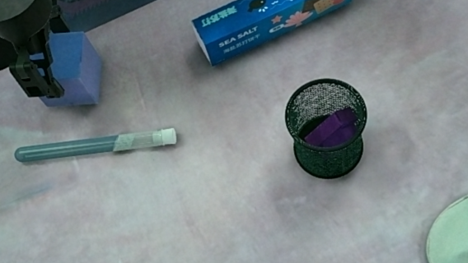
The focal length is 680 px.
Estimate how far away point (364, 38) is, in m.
0.893
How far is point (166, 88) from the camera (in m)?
0.896
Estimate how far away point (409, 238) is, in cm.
77.9
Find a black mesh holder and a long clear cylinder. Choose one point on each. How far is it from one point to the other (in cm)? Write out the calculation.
Black mesh holder: at (318, 169), depth ≈ 80.0 cm
Long clear cylinder: at (70, 148), depth ≈ 85.4 cm
Gap across the image ≈ 30.8 cm
Depth gap = 85.4 − 80.0 = 5.4 cm
Total distance = √(gap across the image² + depth gap²) = √(30.8² + 5.4²) = 31.3 cm
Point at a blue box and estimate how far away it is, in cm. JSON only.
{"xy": [251, 20], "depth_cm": 86.0}
